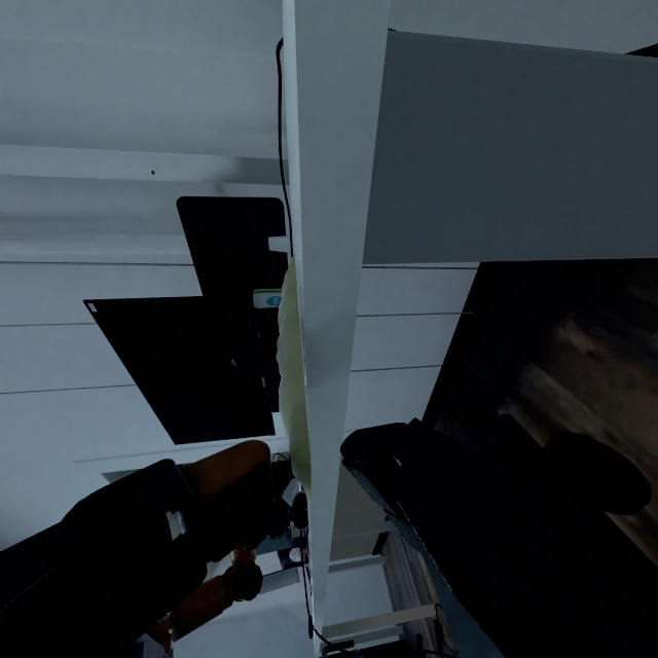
**Question:** Give the depth of pixel x=247, y=518 relative to the camera. [inches]
**Answer:** 3.3 in

**Question:** Quick one: depth of pixel x=180, y=380 in inches?
**Answer:** 29.5 in

**Question:** More than 50 in between the camera and the black monitor at x=196, y=377? (yes/no)
**Answer:** no

**Question:** Give an estimate of the distance between pixel x=180, y=380 and the black monitor at x=196, y=377. [inches]
**Answer:** 1.9 in

